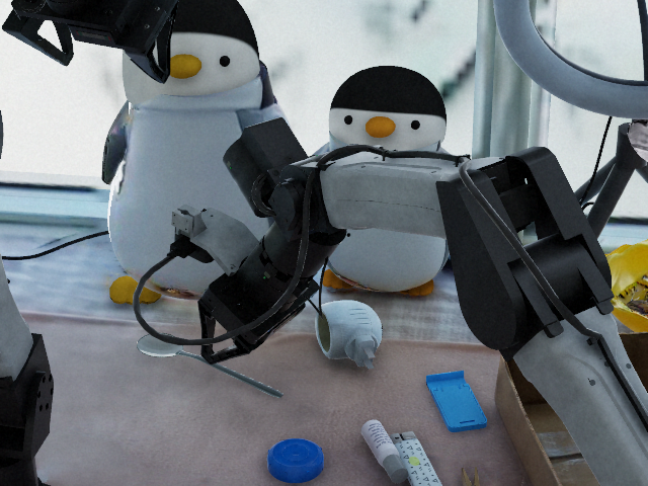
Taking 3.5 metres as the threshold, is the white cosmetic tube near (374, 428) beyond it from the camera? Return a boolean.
false

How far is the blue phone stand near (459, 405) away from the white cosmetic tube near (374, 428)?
0.10 metres

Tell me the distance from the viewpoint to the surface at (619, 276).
1.63 metres

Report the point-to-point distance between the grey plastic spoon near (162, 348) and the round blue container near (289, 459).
0.23 metres

